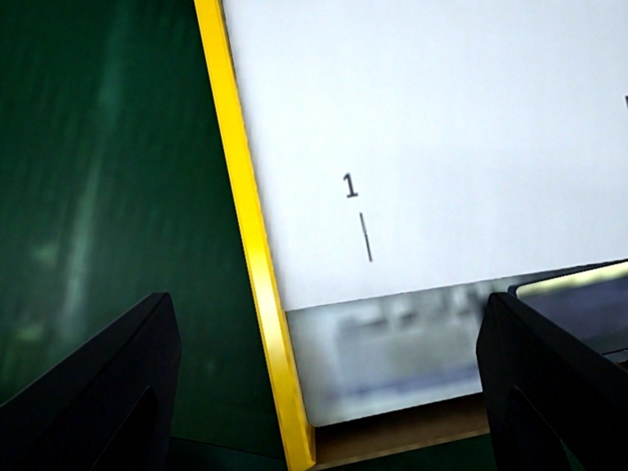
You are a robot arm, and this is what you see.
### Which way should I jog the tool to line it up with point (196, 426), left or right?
That's left.

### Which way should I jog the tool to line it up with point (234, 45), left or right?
That's left.

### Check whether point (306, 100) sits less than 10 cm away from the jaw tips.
yes

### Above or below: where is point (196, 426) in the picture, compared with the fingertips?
Point (196, 426) appears below the fingertips in the picture.

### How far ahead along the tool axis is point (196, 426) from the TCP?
About 4.5 cm, forward only.

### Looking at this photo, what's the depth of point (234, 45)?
Somewhere near 14.3 cm.

